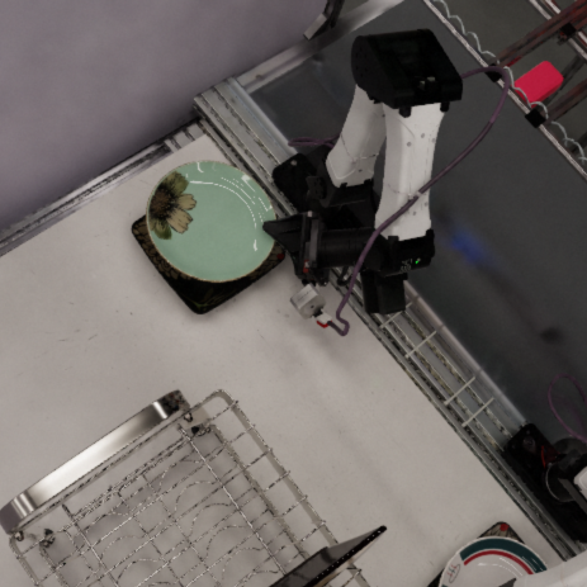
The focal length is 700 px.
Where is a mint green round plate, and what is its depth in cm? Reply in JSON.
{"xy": [211, 204], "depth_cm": 111.0}
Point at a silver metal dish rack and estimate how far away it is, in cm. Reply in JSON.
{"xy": [171, 407], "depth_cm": 66.8}
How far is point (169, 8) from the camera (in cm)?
98.6
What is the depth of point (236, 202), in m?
1.12
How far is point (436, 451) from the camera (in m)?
1.15
